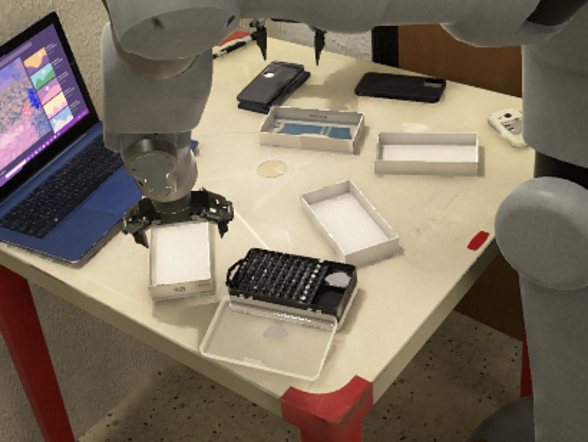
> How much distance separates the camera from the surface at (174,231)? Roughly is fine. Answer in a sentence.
The depth is 1.4 m.
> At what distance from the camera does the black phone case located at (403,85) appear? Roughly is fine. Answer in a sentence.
It's about 1.6 m away.
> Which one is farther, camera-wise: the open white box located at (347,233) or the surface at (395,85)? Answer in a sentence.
The surface at (395,85), it's more distant.
